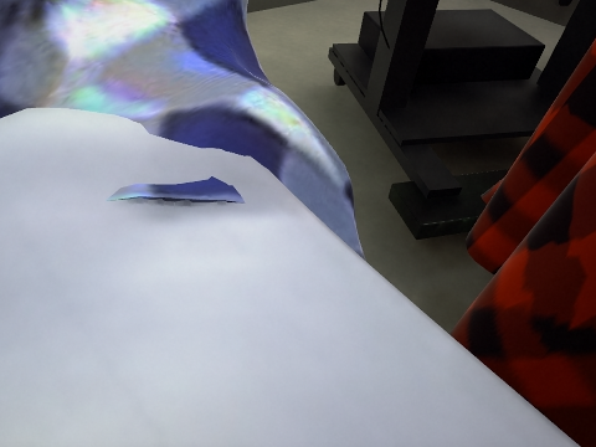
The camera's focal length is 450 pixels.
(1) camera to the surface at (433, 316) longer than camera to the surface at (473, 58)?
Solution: no
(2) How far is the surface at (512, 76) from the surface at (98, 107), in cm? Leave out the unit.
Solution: 131.2
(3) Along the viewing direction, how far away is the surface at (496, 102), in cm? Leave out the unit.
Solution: 115.2
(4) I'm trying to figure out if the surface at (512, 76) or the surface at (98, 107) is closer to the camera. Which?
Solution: surface at (98, 107)
